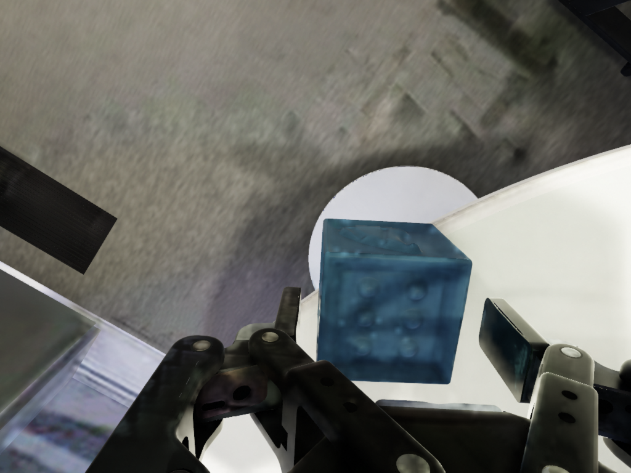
Which of the two, pixel <109, 263> or the blue cube at pixel <415, 294>, is further from the camera?

pixel <109, 263>

quick check: pixel <54, 92> or pixel <356, 365> closer to cam?

pixel <356, 365>

What's the straight distance from the blue cube at pixel <415, 294> over to pixel <257, 350>? No need to be exact.

0.07 meters

Answer this for the image: pixel <257, 350> closer to the camera than pixel <249, 49>? Write 1 for yes and 0 for no.

1

